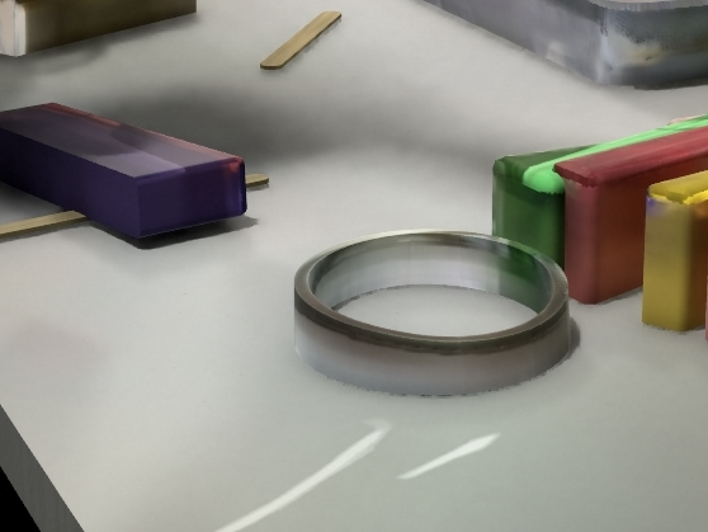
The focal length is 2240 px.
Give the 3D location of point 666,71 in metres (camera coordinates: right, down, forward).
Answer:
(0.129, -0.080, 0.921)

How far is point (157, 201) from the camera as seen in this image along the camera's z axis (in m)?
0.720

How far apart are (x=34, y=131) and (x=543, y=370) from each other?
0.244 meters

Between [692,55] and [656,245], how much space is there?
0.294 metres

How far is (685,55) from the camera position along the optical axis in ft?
3.019

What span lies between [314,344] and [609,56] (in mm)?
334

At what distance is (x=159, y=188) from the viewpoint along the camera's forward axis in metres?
0.719

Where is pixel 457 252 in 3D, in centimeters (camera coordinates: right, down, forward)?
(3.2, -0.4, 68.2)

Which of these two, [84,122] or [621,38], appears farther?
[621,38]

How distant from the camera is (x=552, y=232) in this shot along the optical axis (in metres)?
0.669

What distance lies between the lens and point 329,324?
61.1cm

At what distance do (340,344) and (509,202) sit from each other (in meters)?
0.099

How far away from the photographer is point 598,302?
67.0 centimetres

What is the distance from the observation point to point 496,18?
1.003m

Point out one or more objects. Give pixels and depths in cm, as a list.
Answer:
- plain wooden stick (274, 59): 95.8 cm
- grey tape roll (378, 266): 68.1 cm

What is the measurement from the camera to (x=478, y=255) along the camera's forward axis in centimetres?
67.9

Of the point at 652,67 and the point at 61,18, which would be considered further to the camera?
the point at 61,18

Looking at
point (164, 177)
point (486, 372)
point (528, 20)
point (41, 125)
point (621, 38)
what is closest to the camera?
point (486, 372)
